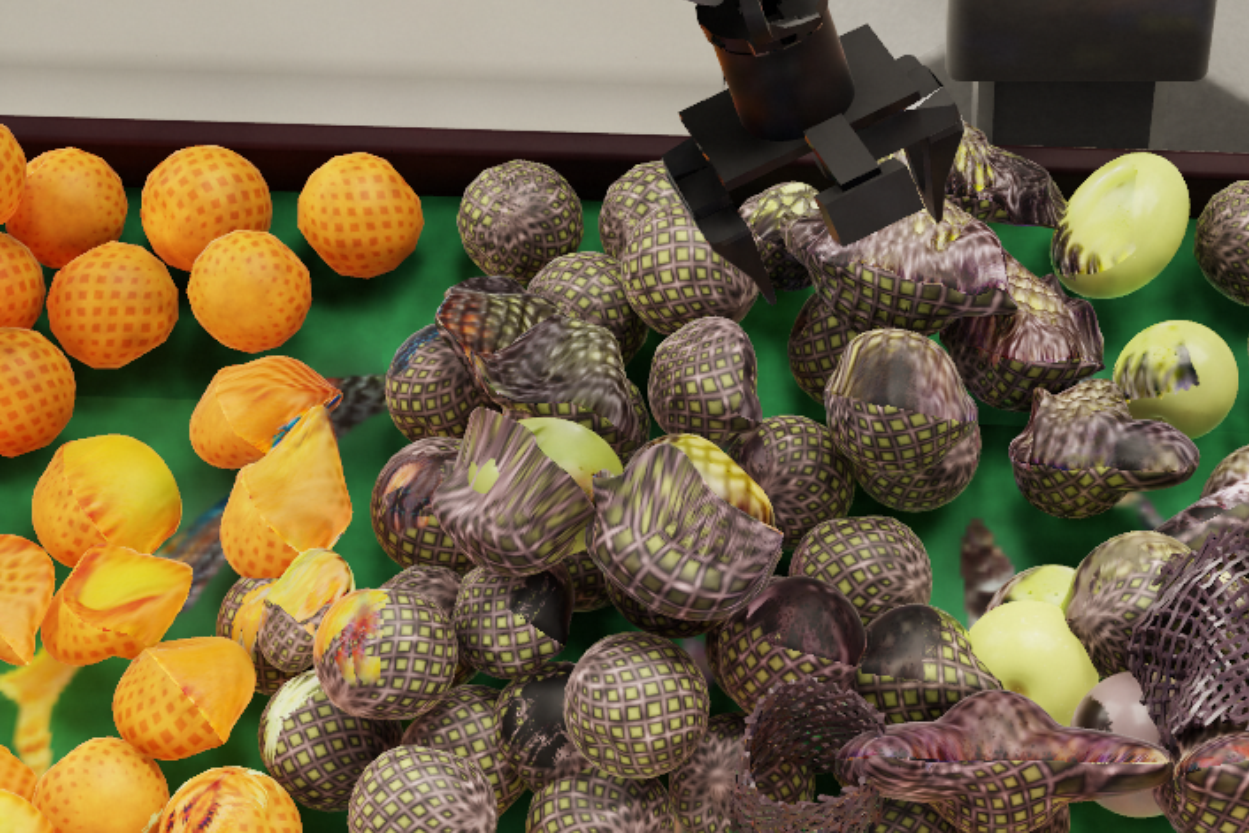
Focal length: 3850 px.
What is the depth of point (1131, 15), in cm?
235.5
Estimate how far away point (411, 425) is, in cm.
208.9
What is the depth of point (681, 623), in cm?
197.7
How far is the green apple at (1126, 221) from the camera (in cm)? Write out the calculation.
Physical size ≈ 8.9 cm
Opposite edges: (1064, 284), (1178, 170)
Size in the image = sqrt((1178 - 1064)^2 + (284 - 170)^2) = 161 px
Depth = focal length * physical size / size in the image = 3850 * 8.9 / 161 = 212.8 cm
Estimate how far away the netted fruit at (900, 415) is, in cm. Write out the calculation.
Physical size ≈ 7.7 cm
Opposite edges: (859, 336), (928, 468)
Size in the image = sqrt((928 - 859)^2 + (468 - 336)^2) = 149 px
Depth = focal length * physical size / size in the image = 3850 * 7.7 / 149 = 199.0 cm
